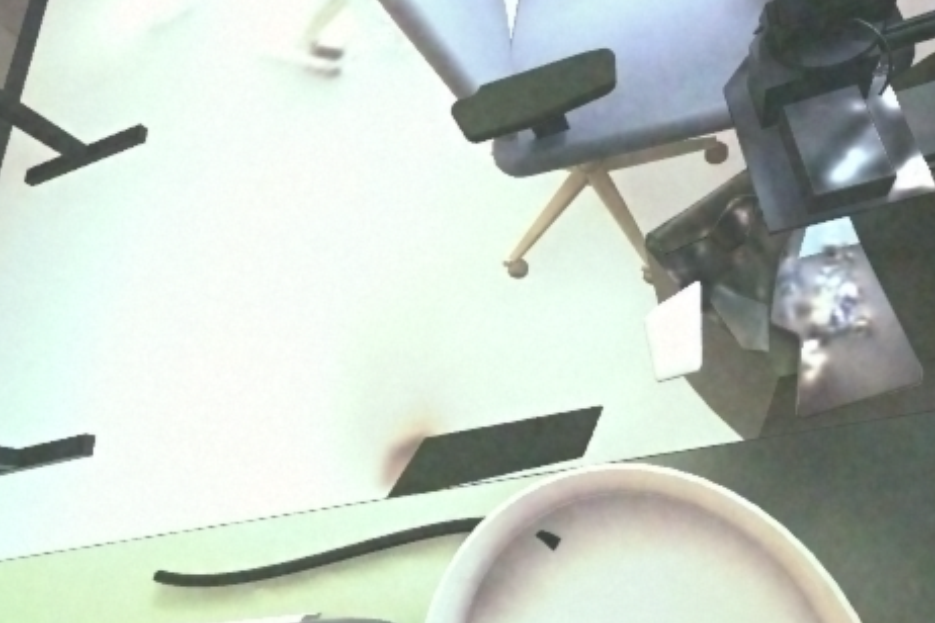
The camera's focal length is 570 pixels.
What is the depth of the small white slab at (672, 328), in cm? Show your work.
Real size ≈ 5.4 cm
Edge pixels: (671, 297), (675, 377)
Size in pixels = √((675 − 671)² + (377 − 297)²) = 80 px
Distance = focal length × real size ÷ size in pixels = 570 × 5.4 ÷ 80 = 38.5 cm
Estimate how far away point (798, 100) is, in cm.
57.9
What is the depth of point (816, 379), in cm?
69.5
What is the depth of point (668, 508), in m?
0.339
